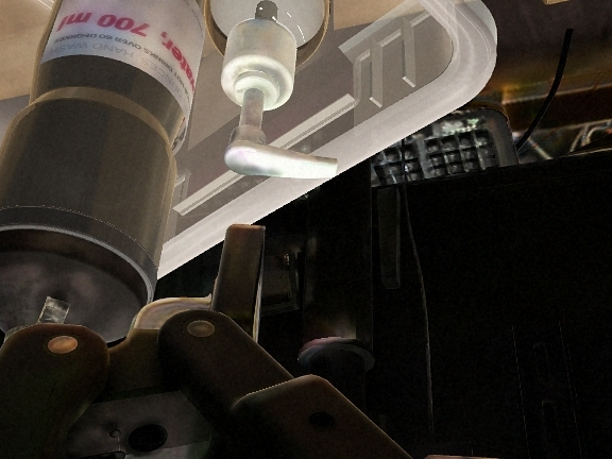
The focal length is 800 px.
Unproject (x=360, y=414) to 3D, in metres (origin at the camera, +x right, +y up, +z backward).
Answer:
(0.006, -0.021, -0.091)

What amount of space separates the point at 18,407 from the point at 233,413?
2.6 cm

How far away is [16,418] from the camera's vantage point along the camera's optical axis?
92 mm

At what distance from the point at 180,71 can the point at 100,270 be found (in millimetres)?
110

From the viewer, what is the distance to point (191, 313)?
11.6 centimetres

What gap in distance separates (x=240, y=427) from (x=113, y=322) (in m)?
0.205

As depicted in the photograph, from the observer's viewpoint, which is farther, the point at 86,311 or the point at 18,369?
the point at 86,311

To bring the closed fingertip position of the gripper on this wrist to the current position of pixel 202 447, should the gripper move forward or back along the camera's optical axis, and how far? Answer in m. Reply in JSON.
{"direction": "back", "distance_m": 0.053}

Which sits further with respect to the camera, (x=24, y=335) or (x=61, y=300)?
(x=61, y=300)

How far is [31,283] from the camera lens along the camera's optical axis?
0.269 metres

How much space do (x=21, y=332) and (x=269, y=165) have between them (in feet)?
0.513

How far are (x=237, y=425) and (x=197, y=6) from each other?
309 millimetres

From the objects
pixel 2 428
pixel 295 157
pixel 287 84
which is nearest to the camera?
pixel 2 428

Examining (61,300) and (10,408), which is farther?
(61,300)

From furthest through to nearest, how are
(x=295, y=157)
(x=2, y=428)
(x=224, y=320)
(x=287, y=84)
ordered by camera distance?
(x=287, y=84) > (x=295, y=157) > (x=224, y=320) > (x=2, y=428)

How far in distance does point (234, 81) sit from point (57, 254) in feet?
0.277

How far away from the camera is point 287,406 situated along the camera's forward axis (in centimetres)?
9.1

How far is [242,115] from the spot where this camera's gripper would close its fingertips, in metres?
0.119

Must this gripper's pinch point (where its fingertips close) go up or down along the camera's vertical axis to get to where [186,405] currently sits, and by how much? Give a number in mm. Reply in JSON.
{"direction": "down", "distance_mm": 19}

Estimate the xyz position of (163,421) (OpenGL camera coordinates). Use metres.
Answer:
(-0.020, -0.027, -0.112)

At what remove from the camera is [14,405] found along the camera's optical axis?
0.094m

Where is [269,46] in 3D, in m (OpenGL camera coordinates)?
(-0.013, 0.063, -0.274)

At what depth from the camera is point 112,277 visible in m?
0.275

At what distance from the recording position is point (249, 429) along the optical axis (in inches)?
3.61

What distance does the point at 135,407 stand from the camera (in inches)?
4.30

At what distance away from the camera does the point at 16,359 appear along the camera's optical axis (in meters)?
0.103

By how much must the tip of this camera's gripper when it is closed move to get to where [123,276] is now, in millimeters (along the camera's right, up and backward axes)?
(-93, -10, -109)
